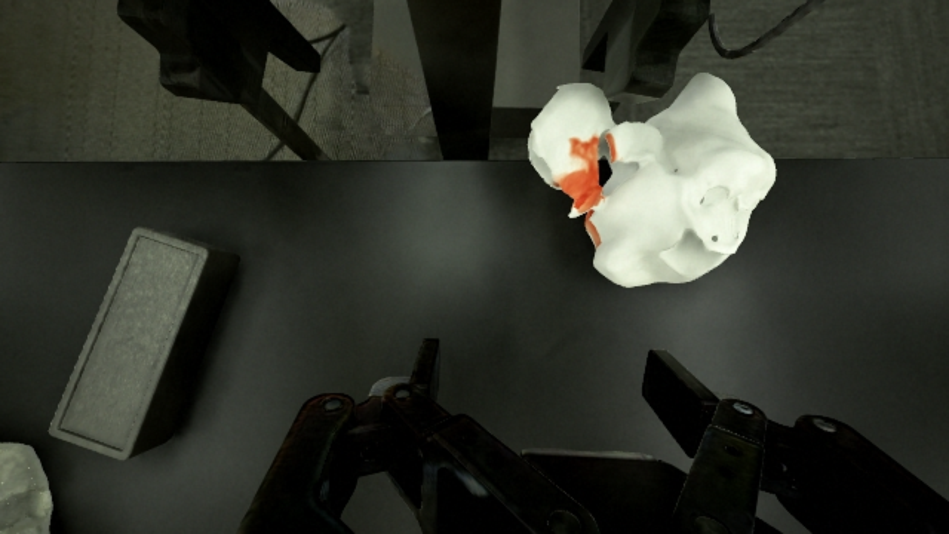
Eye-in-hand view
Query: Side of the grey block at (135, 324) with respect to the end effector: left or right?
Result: Left
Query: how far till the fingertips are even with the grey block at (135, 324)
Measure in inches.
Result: 1.9 inches
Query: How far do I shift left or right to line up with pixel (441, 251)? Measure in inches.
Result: Left by 2.0 inches
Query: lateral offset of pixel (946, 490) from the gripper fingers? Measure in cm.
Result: Right by 26.1 centimeters
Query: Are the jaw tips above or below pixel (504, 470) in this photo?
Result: Above
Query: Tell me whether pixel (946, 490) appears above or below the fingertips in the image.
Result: Below
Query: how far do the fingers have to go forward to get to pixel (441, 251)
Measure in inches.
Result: 3.6 inches
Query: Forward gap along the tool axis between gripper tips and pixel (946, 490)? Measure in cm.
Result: 3.8 centimeters
